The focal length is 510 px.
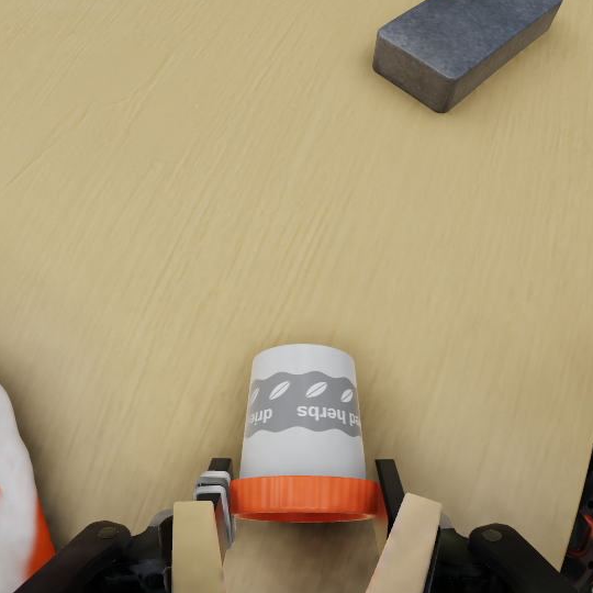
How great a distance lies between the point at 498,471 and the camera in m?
0.188

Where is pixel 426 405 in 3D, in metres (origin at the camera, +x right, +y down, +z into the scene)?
(0.053, 0.043, 0.198)

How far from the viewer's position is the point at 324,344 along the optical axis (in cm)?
20.8

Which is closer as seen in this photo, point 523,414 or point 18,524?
point 18,524

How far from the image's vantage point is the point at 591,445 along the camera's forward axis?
190mm

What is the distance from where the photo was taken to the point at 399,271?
218 millimetres

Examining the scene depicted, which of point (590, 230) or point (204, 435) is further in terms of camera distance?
point (590, 230)

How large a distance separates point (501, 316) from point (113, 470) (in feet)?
0.580

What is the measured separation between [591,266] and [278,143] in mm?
162

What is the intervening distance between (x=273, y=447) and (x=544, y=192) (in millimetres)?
184

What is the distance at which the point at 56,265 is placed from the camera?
0.734 ft

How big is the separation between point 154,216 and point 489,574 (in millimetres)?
198

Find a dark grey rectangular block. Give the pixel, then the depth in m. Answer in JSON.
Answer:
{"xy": [433, 45], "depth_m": 0.230}

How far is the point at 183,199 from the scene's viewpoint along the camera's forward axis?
0.233m

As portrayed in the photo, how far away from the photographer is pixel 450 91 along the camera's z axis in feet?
0.756

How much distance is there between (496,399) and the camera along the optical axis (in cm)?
19.8

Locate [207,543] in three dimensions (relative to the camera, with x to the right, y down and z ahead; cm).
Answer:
(-2.0, 5.3, 10.2)

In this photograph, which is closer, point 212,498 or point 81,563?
point 81,563
